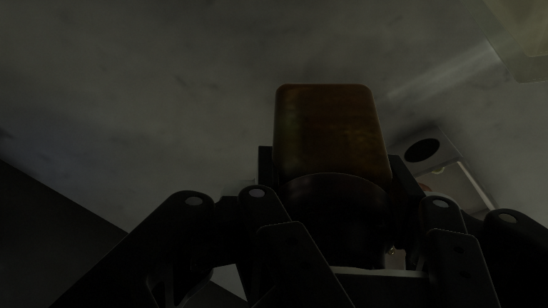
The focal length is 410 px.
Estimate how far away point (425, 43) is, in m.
0.20
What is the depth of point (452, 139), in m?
0.24
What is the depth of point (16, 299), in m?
0.25
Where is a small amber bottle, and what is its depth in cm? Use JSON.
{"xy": [349, 120], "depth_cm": 15.9}
